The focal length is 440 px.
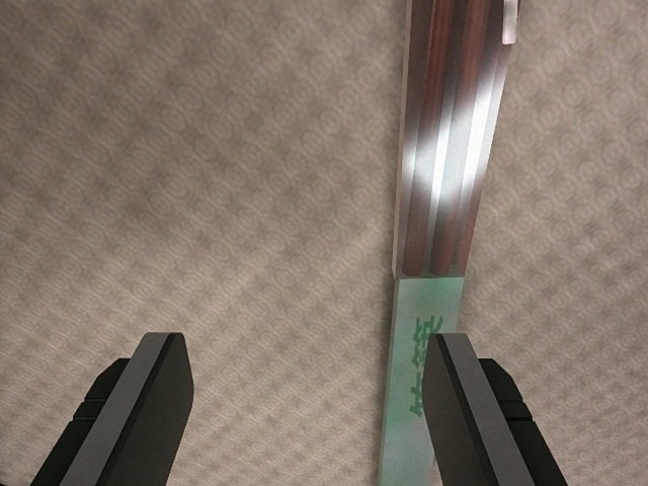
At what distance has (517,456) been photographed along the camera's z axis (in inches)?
2.58

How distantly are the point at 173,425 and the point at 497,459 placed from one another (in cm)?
6.1

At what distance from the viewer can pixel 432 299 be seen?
0.469 ft

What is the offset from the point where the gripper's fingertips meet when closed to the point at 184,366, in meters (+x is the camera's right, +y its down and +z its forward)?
(-0.027, -0.002, 0.000)

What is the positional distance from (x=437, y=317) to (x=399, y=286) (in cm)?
1.9

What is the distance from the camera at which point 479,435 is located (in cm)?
6.9

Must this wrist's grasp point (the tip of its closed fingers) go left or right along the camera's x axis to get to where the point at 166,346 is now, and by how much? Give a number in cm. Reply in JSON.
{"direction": "left", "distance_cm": 2.7}

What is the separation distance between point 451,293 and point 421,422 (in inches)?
2.44

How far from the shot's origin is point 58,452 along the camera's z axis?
0.07 metres

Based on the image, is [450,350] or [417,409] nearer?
[450,350]

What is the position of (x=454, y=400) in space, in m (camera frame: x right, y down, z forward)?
(0.023, 0.028, 0.077)

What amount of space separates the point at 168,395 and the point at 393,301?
0.09 meters

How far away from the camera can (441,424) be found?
0.09 metres

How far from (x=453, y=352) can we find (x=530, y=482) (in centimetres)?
2.7

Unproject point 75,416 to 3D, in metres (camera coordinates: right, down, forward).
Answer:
(-0.044, 0.031, 0.077)

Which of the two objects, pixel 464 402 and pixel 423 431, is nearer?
pixel 464 402

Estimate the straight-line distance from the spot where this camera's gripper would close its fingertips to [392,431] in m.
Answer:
0.10

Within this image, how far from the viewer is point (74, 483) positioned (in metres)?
0.06

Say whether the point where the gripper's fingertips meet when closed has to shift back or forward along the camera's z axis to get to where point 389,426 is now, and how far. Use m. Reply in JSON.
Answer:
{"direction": "forward", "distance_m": 0.078}

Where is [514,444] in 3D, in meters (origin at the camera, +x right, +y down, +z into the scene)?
(0.029, 0.031, 0.067)

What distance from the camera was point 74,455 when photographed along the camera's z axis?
0.230 ft

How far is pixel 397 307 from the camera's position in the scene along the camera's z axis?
0.14 metres

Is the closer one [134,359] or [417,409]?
[134,359]

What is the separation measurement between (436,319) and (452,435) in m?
0.07

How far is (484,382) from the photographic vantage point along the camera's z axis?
0.08 metres
